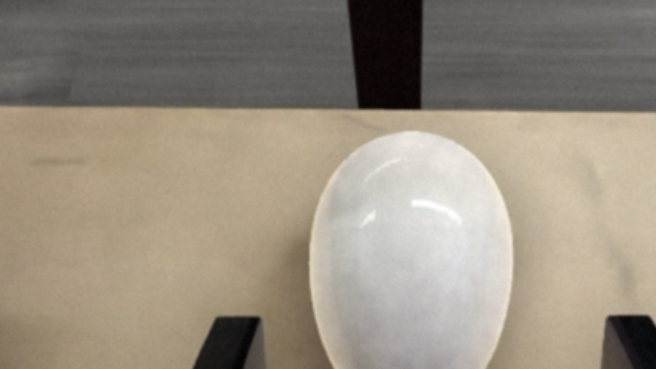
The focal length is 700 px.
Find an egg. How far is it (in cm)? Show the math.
Location: (414, 284)
Endpoints: (310, 276), (512, 276)
Size in pixels = 512 − 310 = 202 px
Physical size ≈ 4.2 cm
Depth = focal length × physical size / size in pixels = 700 × 4.2 / 202 = 14.6 cm
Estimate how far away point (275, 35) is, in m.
1.336
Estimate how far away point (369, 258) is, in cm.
13.8
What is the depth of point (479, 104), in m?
1.267
